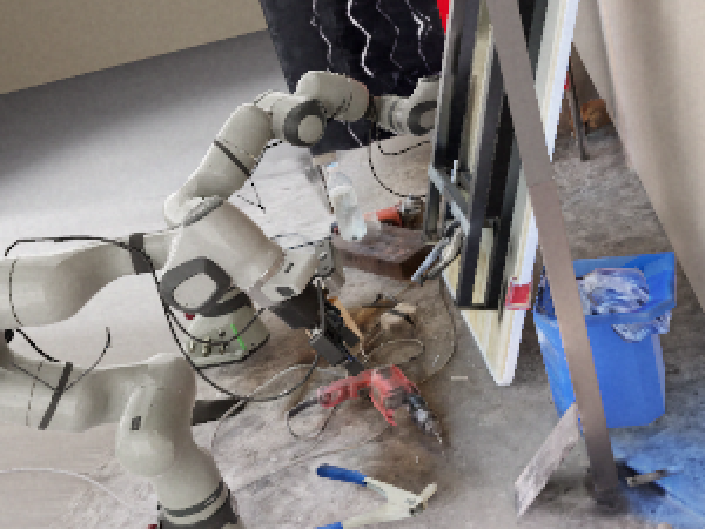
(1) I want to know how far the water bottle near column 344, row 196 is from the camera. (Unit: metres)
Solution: 2.72 m
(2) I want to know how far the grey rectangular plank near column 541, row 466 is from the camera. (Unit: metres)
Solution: 1.78 m
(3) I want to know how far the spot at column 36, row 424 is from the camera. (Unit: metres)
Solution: 1.68 m
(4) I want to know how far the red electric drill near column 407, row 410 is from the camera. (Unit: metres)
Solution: 2.06 m
